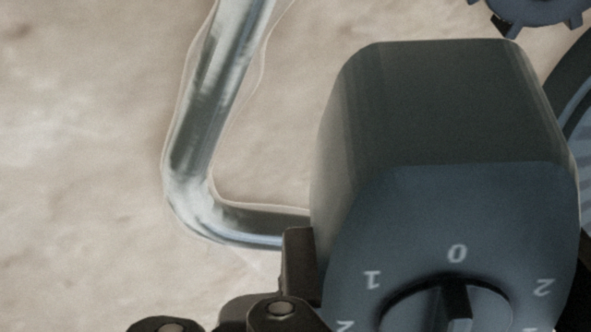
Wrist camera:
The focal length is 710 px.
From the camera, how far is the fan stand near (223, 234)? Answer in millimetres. The depth is 217 millimeters.
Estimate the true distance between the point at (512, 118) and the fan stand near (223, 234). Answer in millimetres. Around 113 millimeters.
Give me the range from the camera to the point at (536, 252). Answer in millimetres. It's about 135 millimeters away.
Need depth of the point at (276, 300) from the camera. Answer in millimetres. About 124 millimeters.
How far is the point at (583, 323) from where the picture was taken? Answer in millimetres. It's about 142 millimeters away.
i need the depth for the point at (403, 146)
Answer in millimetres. About 122 millimeters.
